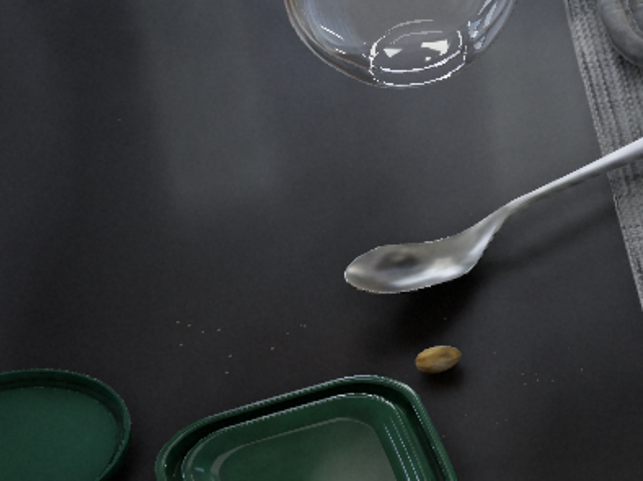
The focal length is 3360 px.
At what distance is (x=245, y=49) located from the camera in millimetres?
1324

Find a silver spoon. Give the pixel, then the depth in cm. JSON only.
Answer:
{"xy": [382, 268], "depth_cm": 116.9}

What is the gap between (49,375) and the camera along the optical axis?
115.7 cm

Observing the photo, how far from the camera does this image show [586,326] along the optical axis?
44.53 inches

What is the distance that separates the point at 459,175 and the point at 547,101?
0.053 meters

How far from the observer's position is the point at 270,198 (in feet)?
4.043

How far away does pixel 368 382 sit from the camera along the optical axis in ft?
3.670

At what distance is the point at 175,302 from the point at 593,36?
0.678ft

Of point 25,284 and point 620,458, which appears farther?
point 25,284

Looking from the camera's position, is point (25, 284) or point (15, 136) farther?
point (15, 136)

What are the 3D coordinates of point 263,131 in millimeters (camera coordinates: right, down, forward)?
(-22, -41, 1271)

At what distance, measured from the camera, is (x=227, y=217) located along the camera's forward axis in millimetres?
1227

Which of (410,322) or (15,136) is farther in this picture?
(15,136)

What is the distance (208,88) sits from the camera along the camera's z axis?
4.279 ft

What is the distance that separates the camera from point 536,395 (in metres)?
1.105

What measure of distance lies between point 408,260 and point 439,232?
0.079 ft

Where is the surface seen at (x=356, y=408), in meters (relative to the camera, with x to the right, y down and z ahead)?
(0.012, 0.056, 1.111)

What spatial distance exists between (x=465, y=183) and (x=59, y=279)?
0.495ft
